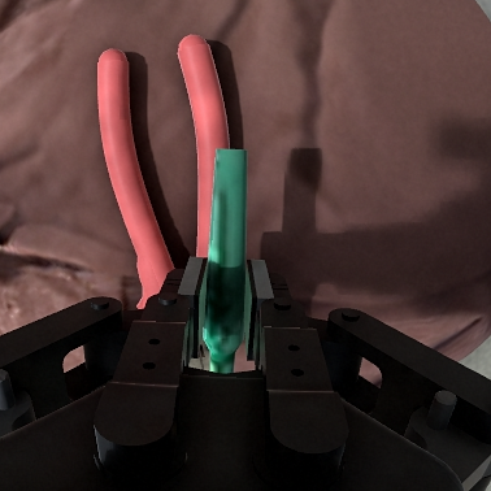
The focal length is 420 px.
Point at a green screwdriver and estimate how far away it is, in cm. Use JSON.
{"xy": [227, 168], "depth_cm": 14.1}
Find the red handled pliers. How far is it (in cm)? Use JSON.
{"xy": [135, 220], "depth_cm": 18.3}
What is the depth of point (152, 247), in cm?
18.6
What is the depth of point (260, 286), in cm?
13.0
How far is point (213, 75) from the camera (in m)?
0.17
